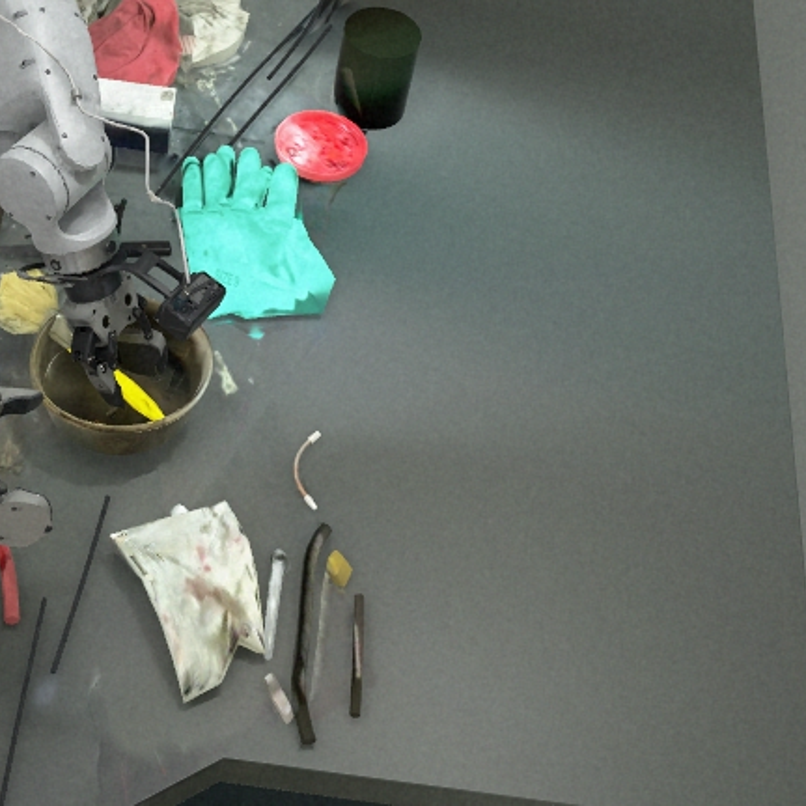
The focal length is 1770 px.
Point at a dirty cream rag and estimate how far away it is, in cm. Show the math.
Position in the image: (219, 36)
Edges: (177, 36), (244, 32)
Size in pixels = sqrt((244 - 177)^2 + (36 - 32)^2) = 67 px
Physical size ≈ 8.3 cm
Depth = focal length * physical size / size in pixels = 1770 * 8.3 / 67 = 219.3 cm
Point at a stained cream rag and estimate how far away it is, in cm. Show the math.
Position in the image: (166, 555)
Edges: (156, 613), (255, 567)
Size in pixels = sqrt((255 - 156)^2 + (613 - 567)^2) = 109 px
Physical size ≈ 10.6 cm
Depth = focal length * physical size / size in pixels = 1770 * 10.6 / 109 = 172.1 cm
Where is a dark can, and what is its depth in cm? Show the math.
Position in the image: (389, 36)
Edges: (337, 61), (412, 75)
Size in pixels = sqrt((412 - 337)^2 + (75 - 61)^2) = 76 px
Physical size ≈ 8.7 cm
Depth = focal length * physical size / size in pixels = 1770 * 8.7 / 76 = 202.6 cm
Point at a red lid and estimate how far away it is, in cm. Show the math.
Position in the image: (321, 150)
Edges: (276, 145), (367, 145)
Size in pixels = 367 - 276 = 91 px
Physical size ≈ 10.6 cm
Depth = focal length * physical size / size in pixels = 1770 * 10.6 / 91 = 206.2 cm
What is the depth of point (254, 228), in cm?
194.7
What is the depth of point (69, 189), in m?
1.60
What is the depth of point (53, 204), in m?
1.59
